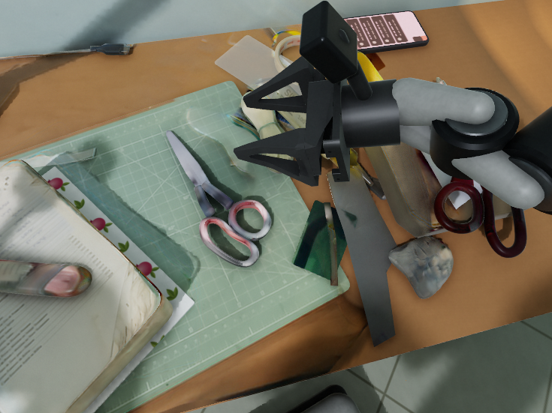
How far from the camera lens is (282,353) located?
0.391m

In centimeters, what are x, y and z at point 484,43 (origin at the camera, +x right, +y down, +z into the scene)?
(31.8, -25.2, 57.6)

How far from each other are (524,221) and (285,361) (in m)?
0.280

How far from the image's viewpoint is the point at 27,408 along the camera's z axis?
307 mm

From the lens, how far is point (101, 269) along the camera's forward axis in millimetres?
345

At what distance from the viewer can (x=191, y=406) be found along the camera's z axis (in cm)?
36.9

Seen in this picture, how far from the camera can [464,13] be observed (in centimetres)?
60.0

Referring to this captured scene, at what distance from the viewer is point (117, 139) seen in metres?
0.459

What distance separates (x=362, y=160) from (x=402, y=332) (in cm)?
19.5

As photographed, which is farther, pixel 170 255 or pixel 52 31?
pixel 52 31

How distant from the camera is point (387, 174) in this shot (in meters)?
0.442

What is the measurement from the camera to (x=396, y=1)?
56.9 centimetres

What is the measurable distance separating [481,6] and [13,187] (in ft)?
2.304

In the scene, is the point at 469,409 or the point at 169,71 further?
the point at 469,409

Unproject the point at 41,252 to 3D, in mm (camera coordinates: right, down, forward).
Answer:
(-205, 38, 347)

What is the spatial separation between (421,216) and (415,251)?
0.128 feet
